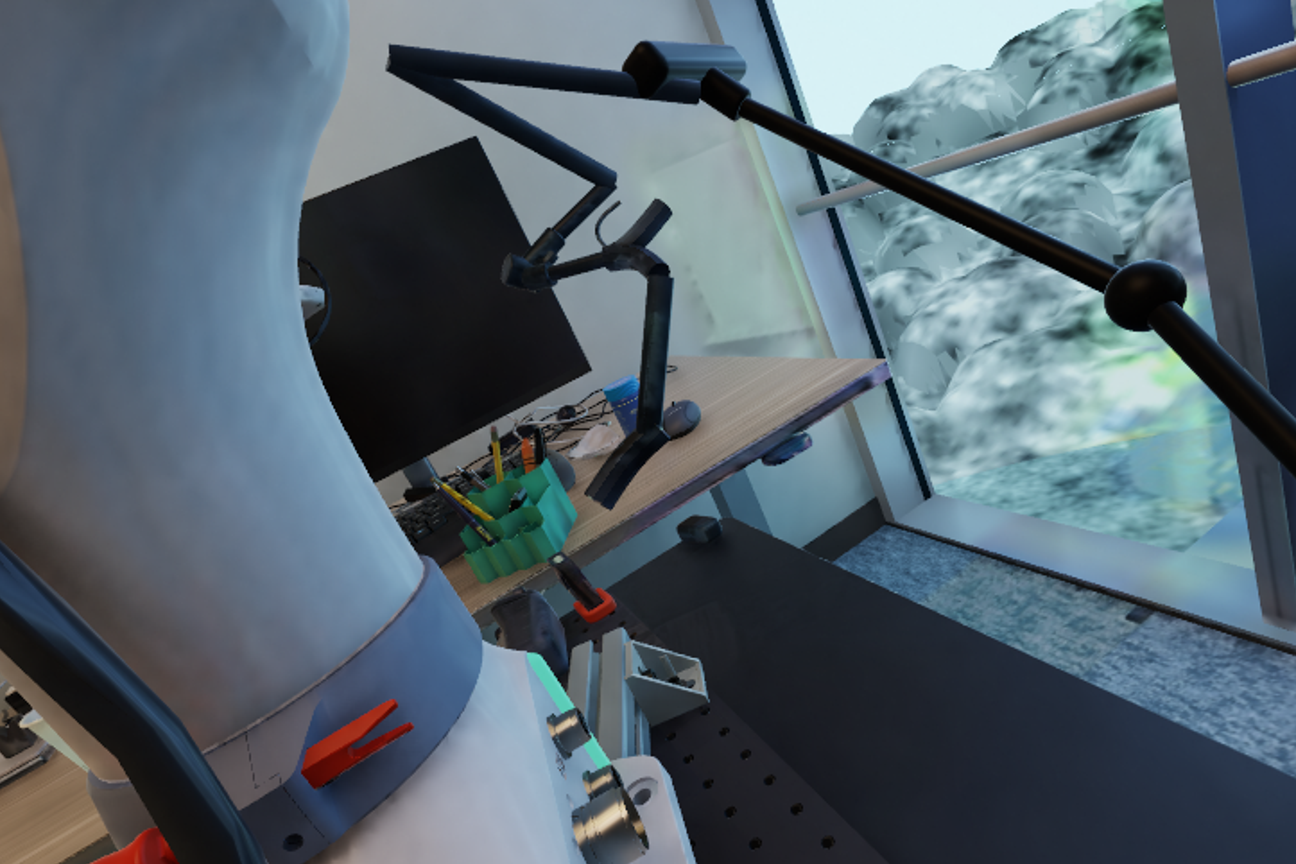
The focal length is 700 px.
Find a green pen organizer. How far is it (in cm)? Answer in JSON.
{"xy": [538, 529], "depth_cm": 78.5}
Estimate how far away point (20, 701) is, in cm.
112.0
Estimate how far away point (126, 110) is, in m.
0.16
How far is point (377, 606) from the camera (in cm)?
22.0
